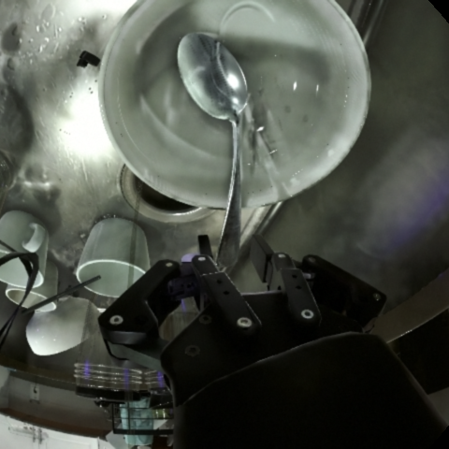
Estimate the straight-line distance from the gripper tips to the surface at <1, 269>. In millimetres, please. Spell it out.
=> two hundred ninety-four millimetres
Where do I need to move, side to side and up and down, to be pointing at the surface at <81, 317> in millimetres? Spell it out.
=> left by two hundred fifteen millimetres, then down by one hundred seventy-nine millimetres
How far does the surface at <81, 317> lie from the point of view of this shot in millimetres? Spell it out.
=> three hundred sixteen millimetres
